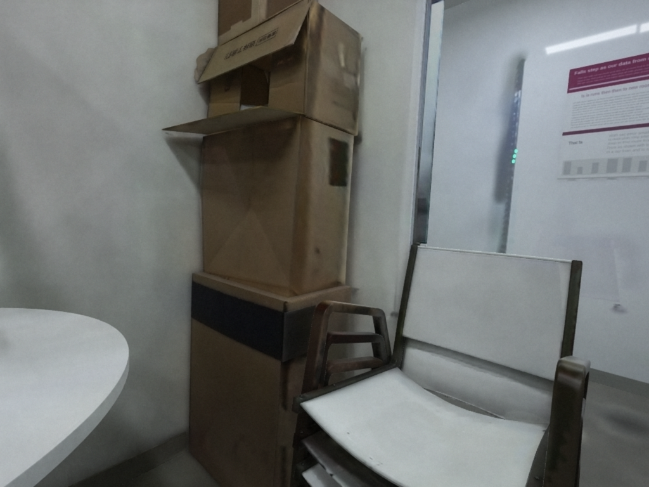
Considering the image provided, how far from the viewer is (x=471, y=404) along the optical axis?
959 mm

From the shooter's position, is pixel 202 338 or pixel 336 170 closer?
pixel 336 170

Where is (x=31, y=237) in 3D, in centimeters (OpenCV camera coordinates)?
(-84.7, -1.7, 94.7)

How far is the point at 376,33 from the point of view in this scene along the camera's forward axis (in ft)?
3.847

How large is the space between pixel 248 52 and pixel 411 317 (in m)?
1.011

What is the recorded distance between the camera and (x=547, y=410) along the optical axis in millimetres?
823

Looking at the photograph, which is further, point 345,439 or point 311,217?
point 311,217

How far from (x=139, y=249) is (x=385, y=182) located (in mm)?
907

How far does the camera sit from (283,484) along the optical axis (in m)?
1.037

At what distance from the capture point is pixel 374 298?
1218 millimetres

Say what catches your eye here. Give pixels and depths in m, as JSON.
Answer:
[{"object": "tall carton", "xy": [272, 226], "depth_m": 1.055}, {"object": "chair", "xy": [485, 318], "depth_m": 0.925}]

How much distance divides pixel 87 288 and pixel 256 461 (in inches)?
30.70

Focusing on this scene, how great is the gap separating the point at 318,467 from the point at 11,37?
53.39 inches

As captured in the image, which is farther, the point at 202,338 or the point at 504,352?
the point at 202,338

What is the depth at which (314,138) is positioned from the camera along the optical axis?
100.9cm

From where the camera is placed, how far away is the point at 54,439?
0.372 m

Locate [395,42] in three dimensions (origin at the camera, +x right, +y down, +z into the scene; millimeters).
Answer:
(244, -687, 1122)

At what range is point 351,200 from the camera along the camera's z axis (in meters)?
1.273
